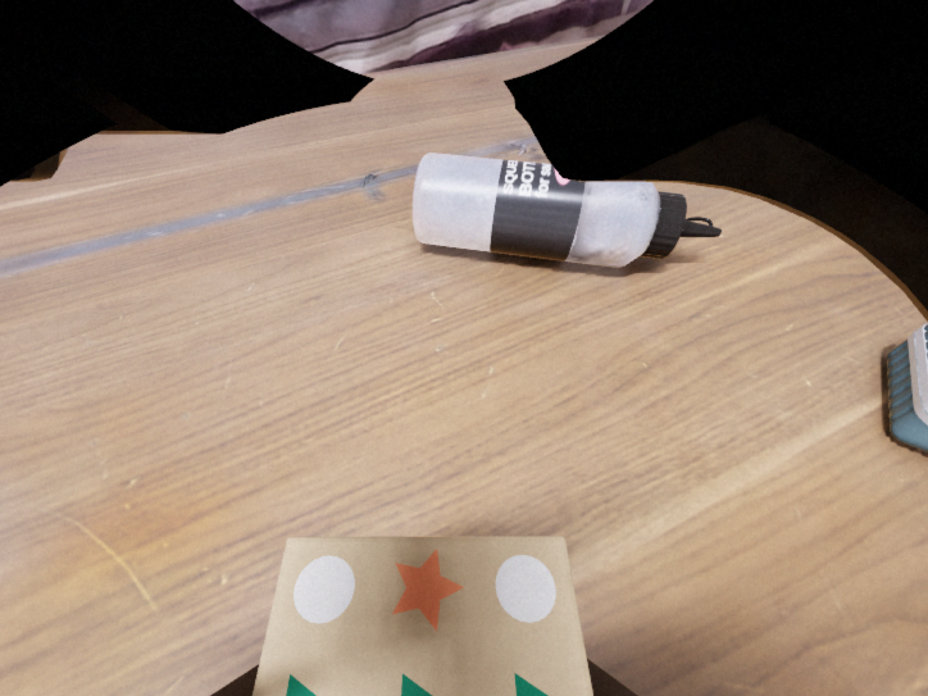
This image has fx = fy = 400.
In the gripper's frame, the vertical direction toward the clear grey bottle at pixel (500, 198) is up.
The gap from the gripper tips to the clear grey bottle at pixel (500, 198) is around 24.9cm.
